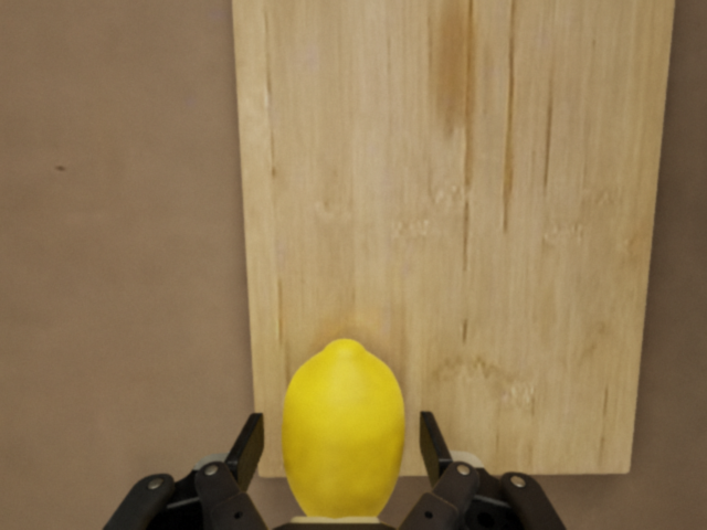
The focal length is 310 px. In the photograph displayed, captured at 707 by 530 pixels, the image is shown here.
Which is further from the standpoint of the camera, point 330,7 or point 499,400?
point 499,400

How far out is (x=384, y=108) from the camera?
6.76 inches

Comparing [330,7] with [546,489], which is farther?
[546,489]

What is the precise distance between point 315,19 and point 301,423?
204mm

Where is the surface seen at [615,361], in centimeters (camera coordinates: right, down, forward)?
(16.0, 5.9, 18.8)

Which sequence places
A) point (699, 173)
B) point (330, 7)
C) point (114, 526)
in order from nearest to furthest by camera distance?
1. point (114, 526)
2. point (330, 7)
3. point (699, 173)

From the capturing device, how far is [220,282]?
19.8cm

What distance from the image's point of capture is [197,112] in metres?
0.186

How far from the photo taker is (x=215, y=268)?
0.647 feet

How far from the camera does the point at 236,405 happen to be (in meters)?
0.208

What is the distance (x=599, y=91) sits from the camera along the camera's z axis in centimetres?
17.0

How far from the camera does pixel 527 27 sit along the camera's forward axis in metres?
0.166

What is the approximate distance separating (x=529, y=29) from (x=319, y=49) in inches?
4.50

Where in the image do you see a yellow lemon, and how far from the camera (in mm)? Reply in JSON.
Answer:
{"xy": [320, 456], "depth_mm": 127}

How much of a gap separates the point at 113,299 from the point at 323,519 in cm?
18.6

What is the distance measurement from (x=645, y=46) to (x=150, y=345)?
0.341m

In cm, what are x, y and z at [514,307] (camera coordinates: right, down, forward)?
(9.6, 2.5, 18.4)

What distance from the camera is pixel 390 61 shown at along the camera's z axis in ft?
0.554
